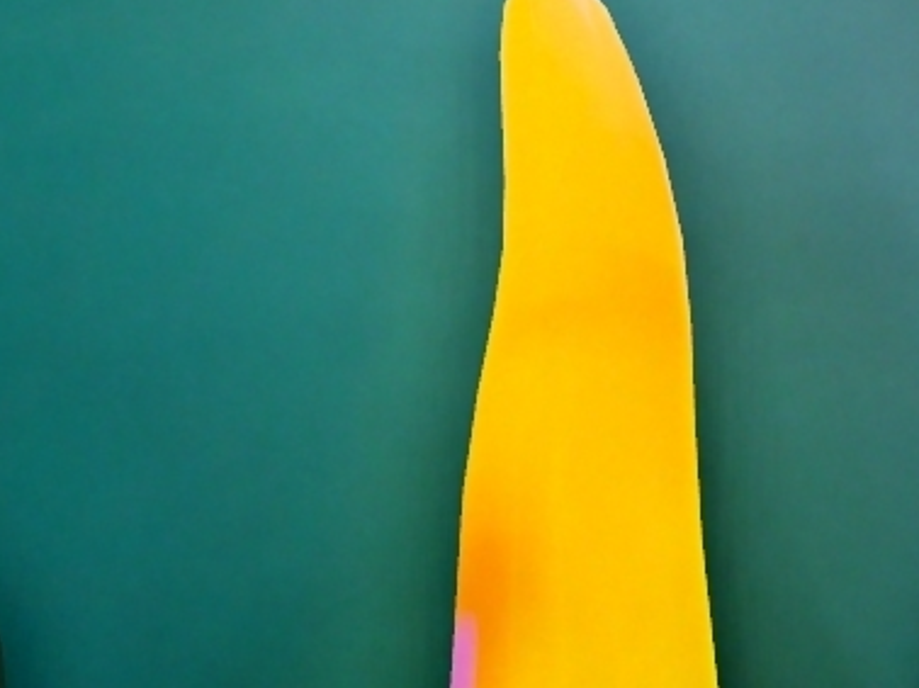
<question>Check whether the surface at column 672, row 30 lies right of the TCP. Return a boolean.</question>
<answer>True</answer>
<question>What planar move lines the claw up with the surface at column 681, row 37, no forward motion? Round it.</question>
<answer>Right: 2 centimeters, then up: 2 centimeters.</answer>
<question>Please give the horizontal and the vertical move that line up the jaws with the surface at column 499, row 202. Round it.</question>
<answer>Right: 0 centimeters, then up: 1 centimeter.</answer>
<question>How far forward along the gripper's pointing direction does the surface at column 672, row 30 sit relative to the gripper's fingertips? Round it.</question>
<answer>6 centimeters.</answer>
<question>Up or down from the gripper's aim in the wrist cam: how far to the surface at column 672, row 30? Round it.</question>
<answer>Up: 2 centimeters.</answer>
